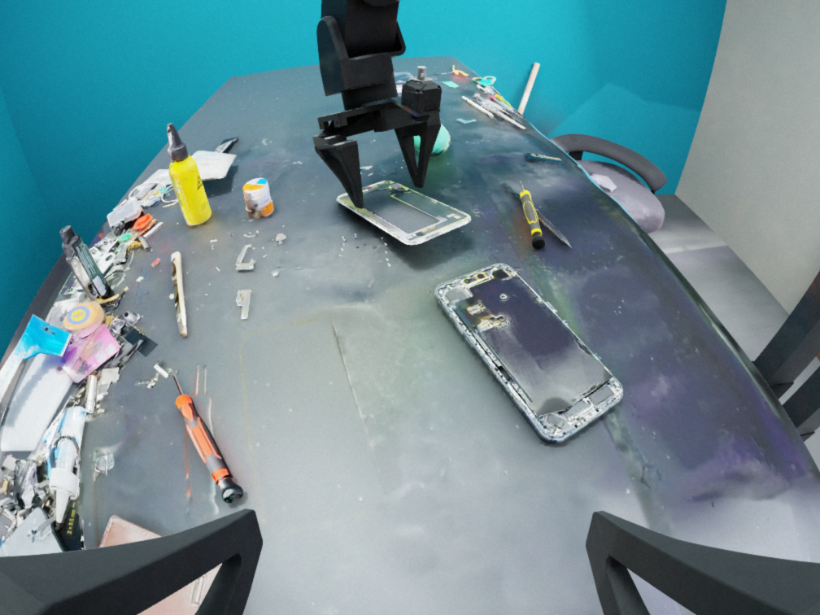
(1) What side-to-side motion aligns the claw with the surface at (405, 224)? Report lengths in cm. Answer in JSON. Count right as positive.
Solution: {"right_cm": -2.2}
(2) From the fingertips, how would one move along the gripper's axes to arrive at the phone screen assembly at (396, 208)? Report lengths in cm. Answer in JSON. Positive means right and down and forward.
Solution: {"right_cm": -3.4, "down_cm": -11.4, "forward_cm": 33.9}
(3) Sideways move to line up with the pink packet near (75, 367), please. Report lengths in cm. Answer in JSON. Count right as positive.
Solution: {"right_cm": -31.9}
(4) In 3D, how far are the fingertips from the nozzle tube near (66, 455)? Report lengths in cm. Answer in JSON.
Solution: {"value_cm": 29.8}
